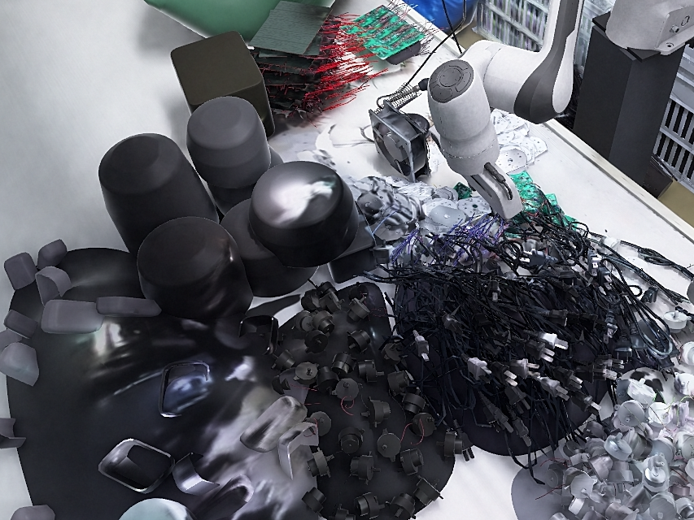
The crate @ column 481, row 31 vs the spot at pixel column 352, row 93, which is nearer the lens?
Answer:
the spot at pixel column 352, row 93
the spot at pixel column 314, row 433 further from lens than the spot at pixel column 537, row 146
(Y/N)
Answer:
N
Tell me which of the spot at pixel column 517, row 6 and the spot at pixel column 569, row 419 sits nearer to the lens.
Answer:
the spot at pixel column 569, row 419
